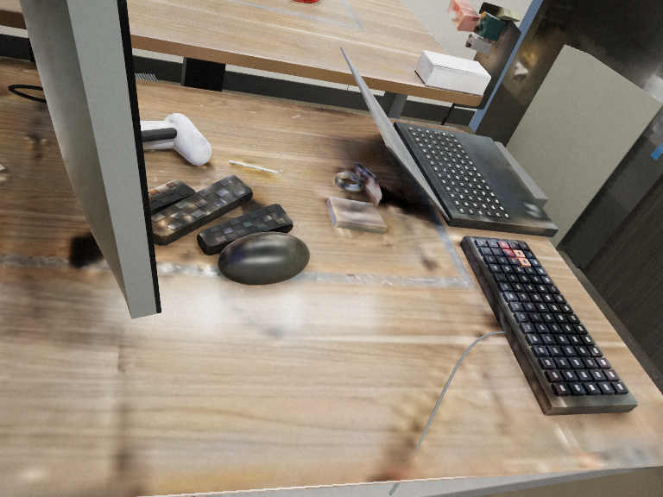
3cm: is the black computer mouse near (x=280, y=261) wider than that? Yes or no?
=> yes
Which is physically bigger? the black computer mouse near (x=280, y=261) or the black keyboard near (x=559, y=372)
=> the black keyboard
How long is the white box near (x=473, y=82) in actual size? No need to be exact.
=> 15cm
Identify the one closer to the camera: the black laptop near (x=486, y=185) or the white box near (x=473, y=82).
=> the black laptop
